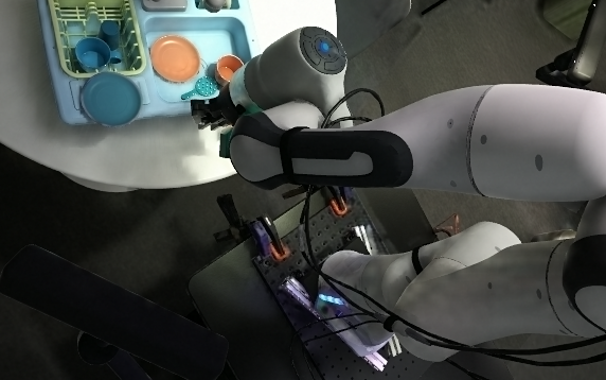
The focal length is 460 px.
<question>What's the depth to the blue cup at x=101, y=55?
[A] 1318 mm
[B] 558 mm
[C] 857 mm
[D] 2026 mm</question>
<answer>C</answer>
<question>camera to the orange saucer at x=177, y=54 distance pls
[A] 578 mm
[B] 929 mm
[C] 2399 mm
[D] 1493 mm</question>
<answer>B</answer>
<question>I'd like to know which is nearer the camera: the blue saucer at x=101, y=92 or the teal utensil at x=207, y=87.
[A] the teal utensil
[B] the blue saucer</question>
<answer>B</answer>
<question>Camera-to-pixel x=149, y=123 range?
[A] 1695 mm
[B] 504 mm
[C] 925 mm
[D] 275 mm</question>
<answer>C</answer>
